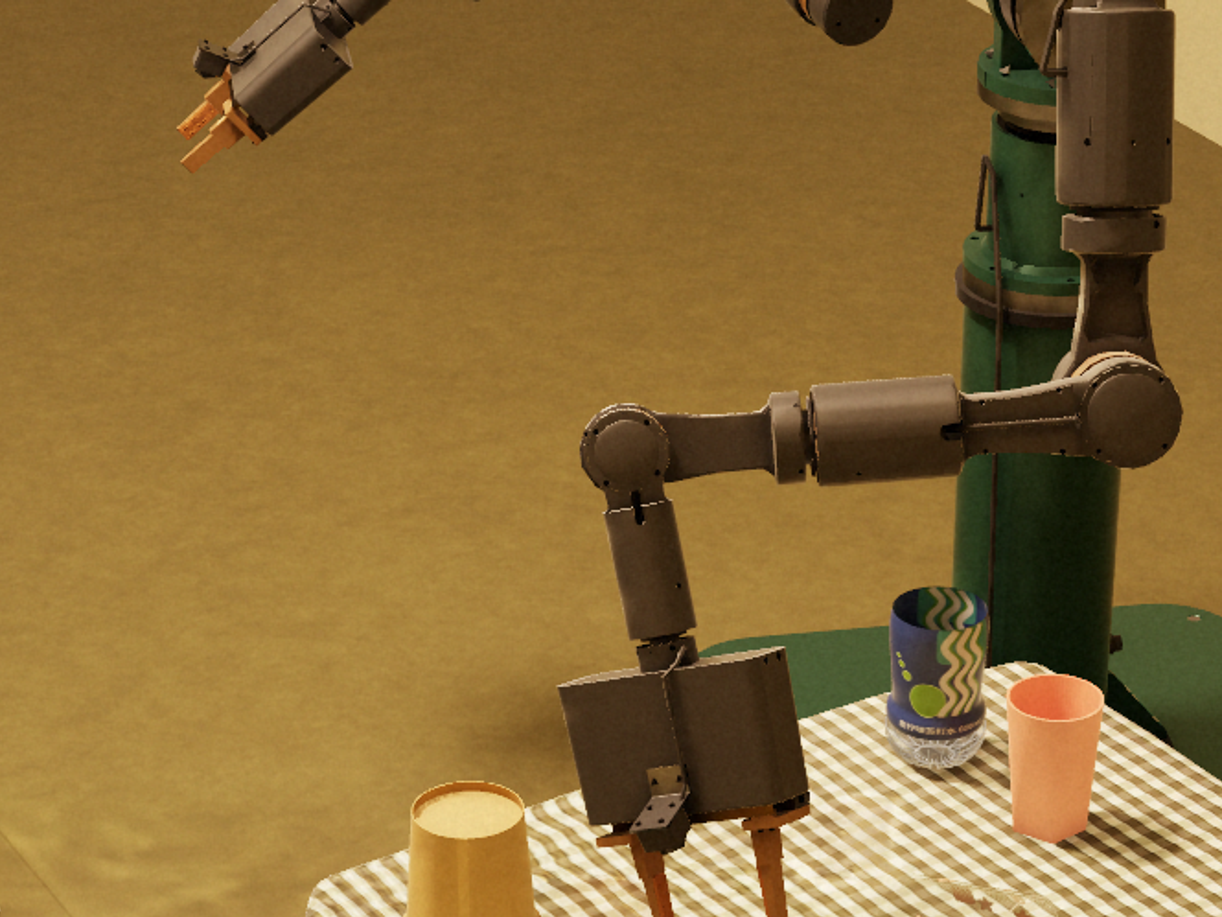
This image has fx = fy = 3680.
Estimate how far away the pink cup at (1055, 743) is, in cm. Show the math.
True size ≈ 11.4 cm
Edge pixels: (1055, 673), (1055, 842)
Size in pixels = 842 − 673 = 169 px
Distance from the camera = focal length × true size ÷ size in pixels = 3680 × 11.4 ÷ 169 = 248.2 cm
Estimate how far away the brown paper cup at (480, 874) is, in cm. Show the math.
True size ≈ 7.7 cm
Edge pixels: (408, 874), (531, 874)
Size in pixels = 531 − 408 = 123 px
Distance from the camera = focal length × true size ÷ size in pixels = 3680 × 7.7 ÷ 123 = 230.4 cm
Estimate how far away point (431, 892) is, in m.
2.30
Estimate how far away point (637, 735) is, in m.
2.19
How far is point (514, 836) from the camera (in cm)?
229.9
